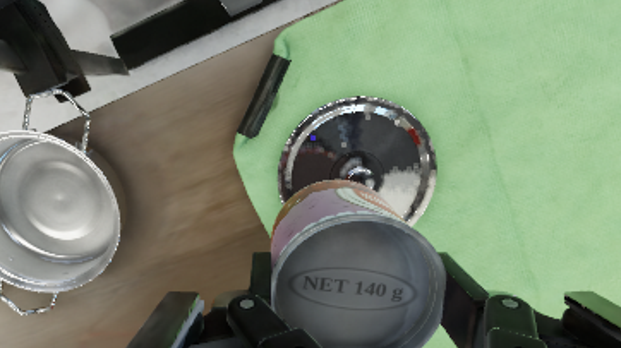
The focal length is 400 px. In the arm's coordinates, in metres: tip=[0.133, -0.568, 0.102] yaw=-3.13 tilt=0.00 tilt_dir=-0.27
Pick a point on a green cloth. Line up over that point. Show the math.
Green cloth: at (589, 162)
Going straight down, the gripper lands at: (334, 239)
Error right in the image ≈ 0.164 m
Error up in the image ≈ 0.026 m
Image right, in the arm's axes = (cos(yaw), sin(yaw)) = (cos(-3.13), sin(-3.13)) = (-1.000, -0.012)
Image up, in the arm's axes = (-sin(yaw), cos(yaw)) = (0.012, -1.000)
Move = error right × image right + error up × image up = 0.164 × (-1.000, -0.012) + 0.026 × (0.012, -1.000) = (-0.164, -0.028) m
Target = tip + move = (0.133, -0.568) + (-0.164, -0.028) = (-0.031, -0.596) m
Length of the move = √((-0.164)² + (-0.028)²) = 0.166 m
Lined up before moving (within 0.02 m)? 0.166 ≥ 0.02, so no
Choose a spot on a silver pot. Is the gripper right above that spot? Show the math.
Silver pot: at (47, 189)
Going straight down, the gripper lands at: (334, 239)
Error right in the image ≈ -0.175 m
Error up in the image ≈ 0.010 m
Image right, in the arm's axes = (cos(yaw), sin(yaw)) = (cos(-3.13), sin(-3.13)) = (-1.000, -0.012)
Image up, in the arm's axes = (-sin(yaw), cos(yaw)) = (0.012, -1.000)
Move = error right × image right + error up × image up = -0.175 × (-1.000, -0.012) + 0.010 × (0.012, -1.000) = (0.175, -0.008) m
Target = tip + move = (0.133, -0.568) + (0.175, -0.008) = (0.308, -0.576) m
Length of the move = √(0.175² + (-0.008)²) = 0.175 m
Lined up (within 0.02 m)? 0.175 ≥ 0.02, so no
